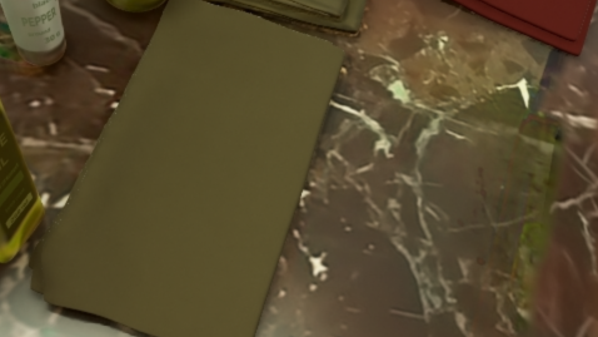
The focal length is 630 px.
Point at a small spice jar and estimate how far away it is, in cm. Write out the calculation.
Position in the image: (18, 4)
Opposite edges: (8, 23), (61, 13)
Span in the image = √((61 − 8)² + (23 − 13)²) = 54 px
True span ≈ 3.4 cm
Depth = focal length × true span ÷ span in the image = 630 × 3.4 ÷ 54 = 39.7 cm
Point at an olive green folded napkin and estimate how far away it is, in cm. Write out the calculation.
Position in the image: (214, 162)
Opposite edges: (97, 141), (296, 206)
Span in the image = √((296 − 97)² + (206 − 141)²) = 209 px
True span ≈ 13.3 cm
Depth = focal length × true span ÷ span in the image = 630 × 13.3 ÷ 209 = 40.1 cm
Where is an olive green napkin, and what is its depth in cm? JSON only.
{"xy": [353, 23], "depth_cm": 48.7}
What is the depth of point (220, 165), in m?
0.407
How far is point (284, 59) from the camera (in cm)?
45.7
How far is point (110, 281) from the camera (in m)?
0.357
